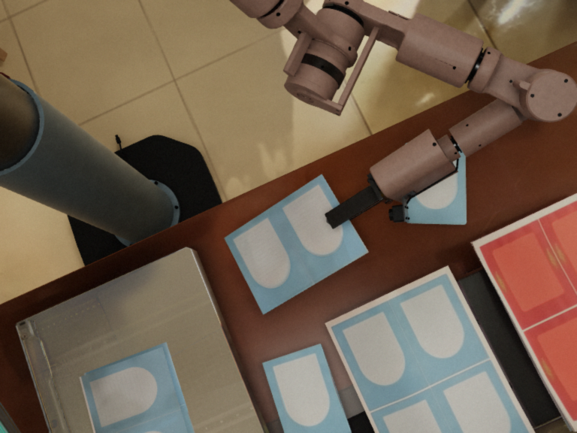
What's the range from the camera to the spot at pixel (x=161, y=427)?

35.6 in

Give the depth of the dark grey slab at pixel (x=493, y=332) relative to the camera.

35.5 in

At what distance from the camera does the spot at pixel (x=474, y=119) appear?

32.0 in

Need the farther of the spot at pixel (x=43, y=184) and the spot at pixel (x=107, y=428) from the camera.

the spot at pixel (x=43, y=184)

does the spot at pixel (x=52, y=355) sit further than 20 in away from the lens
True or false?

true

